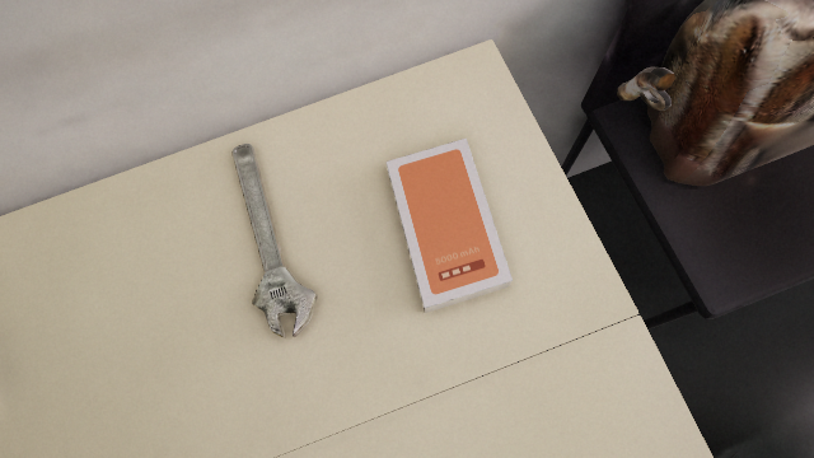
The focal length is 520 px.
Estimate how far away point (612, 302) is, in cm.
58.0
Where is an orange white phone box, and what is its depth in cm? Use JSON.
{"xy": [467, 249], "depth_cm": 57.5}
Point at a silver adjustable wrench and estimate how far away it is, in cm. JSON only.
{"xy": [276, 303], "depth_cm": 58.2}
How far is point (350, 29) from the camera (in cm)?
60.3
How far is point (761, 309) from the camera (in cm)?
129.3
